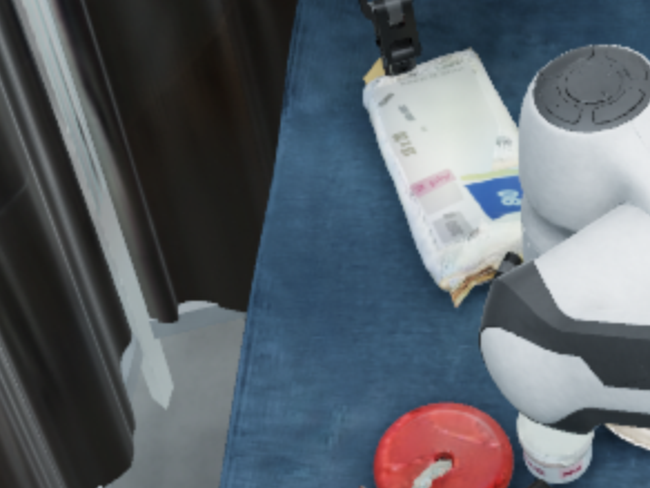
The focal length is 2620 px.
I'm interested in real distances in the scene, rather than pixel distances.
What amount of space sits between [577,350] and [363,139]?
63.0 cm

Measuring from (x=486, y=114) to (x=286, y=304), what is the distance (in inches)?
7.97

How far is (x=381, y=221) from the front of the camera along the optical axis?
195.5 cm

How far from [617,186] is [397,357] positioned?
0.449 m

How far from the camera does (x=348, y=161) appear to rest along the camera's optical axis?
1.986 metres

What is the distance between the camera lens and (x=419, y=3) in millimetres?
2055

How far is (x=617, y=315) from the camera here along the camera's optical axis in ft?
4.512

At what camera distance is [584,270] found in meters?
1.439

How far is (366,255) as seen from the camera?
6.368 feet

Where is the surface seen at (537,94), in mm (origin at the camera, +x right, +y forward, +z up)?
(119, 1477, 84)

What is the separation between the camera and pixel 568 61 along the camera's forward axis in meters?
1.486

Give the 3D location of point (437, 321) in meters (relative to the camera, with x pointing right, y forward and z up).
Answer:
(0.082, 1.905, -0.057)

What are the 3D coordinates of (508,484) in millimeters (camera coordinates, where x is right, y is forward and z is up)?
(128, 1822, -167)

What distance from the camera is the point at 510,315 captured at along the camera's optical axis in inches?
56.57

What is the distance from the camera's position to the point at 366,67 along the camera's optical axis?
202.8 cm
